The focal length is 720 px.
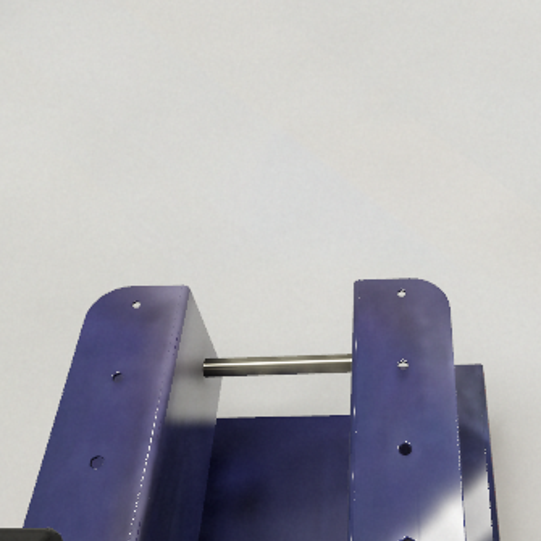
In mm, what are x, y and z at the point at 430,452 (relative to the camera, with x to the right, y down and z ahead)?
(35, 41, 156)

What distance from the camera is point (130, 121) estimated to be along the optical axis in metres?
0.369

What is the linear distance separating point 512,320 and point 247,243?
0.115 meters

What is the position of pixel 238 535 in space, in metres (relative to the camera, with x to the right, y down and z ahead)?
(-0.009, 0.084, 0.233)

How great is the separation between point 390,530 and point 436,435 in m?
0.024

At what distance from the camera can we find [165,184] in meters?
0.338

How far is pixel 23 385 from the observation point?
0.283 metres

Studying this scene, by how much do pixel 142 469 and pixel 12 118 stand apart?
0.262 m

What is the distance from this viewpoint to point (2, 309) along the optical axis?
0.307 meters

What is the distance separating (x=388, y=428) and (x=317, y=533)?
3.29 inches

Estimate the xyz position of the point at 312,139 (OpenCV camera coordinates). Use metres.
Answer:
(0.021, -0.062, 0.345)

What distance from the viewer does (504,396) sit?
248 mm

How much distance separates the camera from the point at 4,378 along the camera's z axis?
28.6 centimetres

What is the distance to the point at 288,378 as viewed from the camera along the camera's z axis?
267 mm

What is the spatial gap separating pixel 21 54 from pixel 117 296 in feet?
0.859

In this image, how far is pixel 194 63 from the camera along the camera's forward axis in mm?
392

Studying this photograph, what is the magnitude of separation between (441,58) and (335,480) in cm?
23.3

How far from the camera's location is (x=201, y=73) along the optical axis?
1.266ft
